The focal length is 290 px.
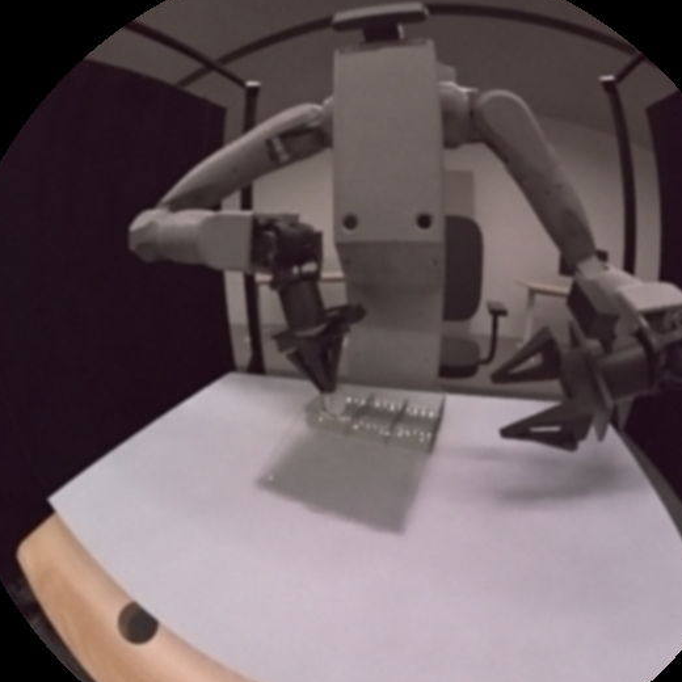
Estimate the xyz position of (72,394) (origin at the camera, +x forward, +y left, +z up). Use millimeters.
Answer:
(834, 1125, -176)

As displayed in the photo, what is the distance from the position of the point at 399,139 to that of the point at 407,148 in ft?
0.071

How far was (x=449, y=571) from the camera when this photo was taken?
0.177m

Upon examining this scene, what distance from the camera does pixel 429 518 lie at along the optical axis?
24.0cm

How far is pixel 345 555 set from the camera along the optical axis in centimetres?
20.7

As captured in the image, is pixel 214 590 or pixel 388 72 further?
pixel 388 72

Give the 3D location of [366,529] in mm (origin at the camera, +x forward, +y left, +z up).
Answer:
(235, -22, -179)

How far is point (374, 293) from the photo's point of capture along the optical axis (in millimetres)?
534

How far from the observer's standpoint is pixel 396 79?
352 mm

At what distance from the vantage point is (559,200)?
414 mm

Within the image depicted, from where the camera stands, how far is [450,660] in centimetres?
9.8

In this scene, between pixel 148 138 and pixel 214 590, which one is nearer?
pixel 214 590

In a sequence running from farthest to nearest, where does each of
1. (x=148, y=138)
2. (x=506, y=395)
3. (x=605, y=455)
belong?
(x=506, y=395), (x=148, y=138), (x=605, y=455)

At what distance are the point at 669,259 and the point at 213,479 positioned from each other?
6.520ft

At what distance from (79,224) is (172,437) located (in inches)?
44.83

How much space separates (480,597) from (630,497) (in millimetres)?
245

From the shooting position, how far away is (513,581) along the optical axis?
0.150m
